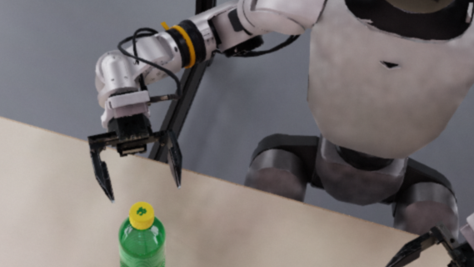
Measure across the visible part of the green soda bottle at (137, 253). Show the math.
Actual size ≈ 5.7 cm
Endpoints: (119, 253), (165, 253)
Size in pixels = 165 − 119 = 46 px
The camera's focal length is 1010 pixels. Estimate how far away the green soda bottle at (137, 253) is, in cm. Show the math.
Depth = focal length × actual size / size in pixels = 1010 × 5.7 / 46 = 125.2 cm
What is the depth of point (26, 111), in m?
2.440
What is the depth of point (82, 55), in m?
2.555
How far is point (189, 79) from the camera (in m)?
2.380
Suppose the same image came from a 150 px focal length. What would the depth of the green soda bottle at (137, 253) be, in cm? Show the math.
Depth = focal length × actual size / size in pixels = 150 × 5.7 / 46 = 18.6 cm
